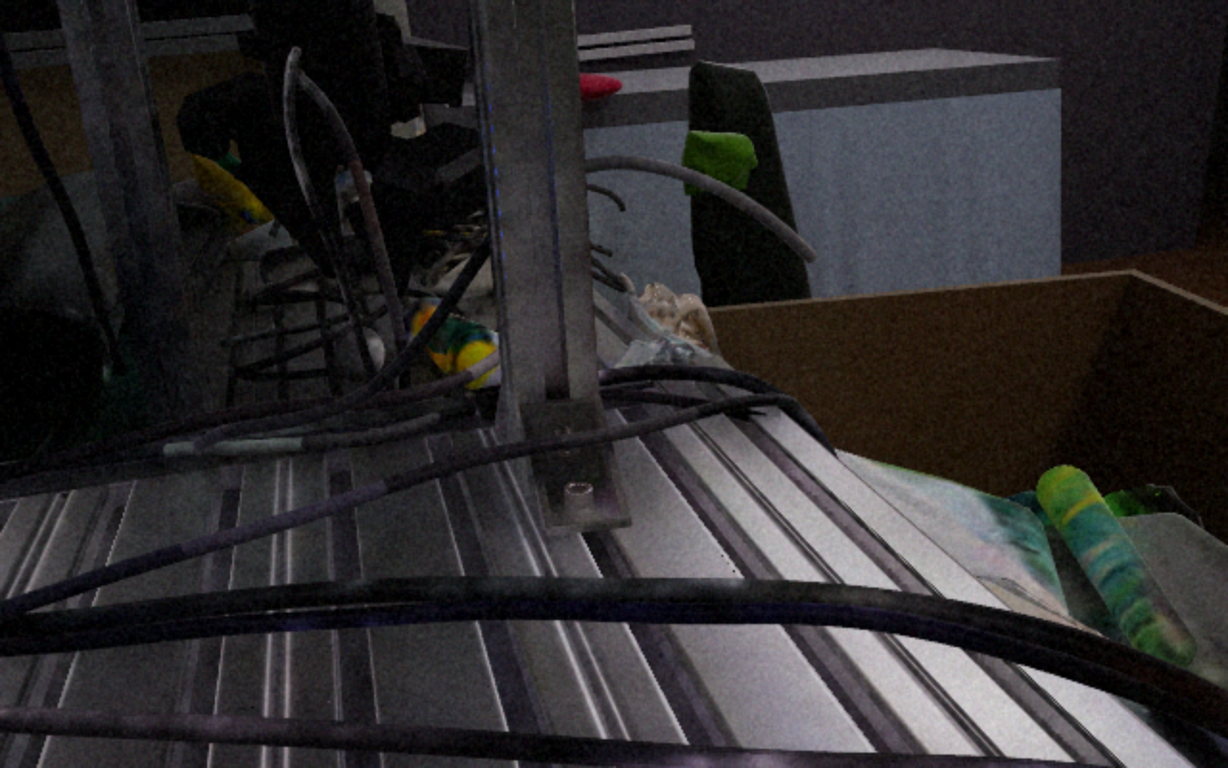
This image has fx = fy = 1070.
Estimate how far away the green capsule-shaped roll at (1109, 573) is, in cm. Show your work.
Physical size ≈ 3.4 cm
Opposite edges: (1092, 585), (1139, 554)
Size in the image = √((1139 − 1092)² + (585 − 554)²) = 56 px
Distance = focal length × physical size / size in the image = 1070 × 3.4 / 56 = 65.0 cm
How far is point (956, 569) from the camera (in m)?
0.32
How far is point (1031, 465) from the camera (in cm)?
139.2
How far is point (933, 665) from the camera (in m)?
0.27
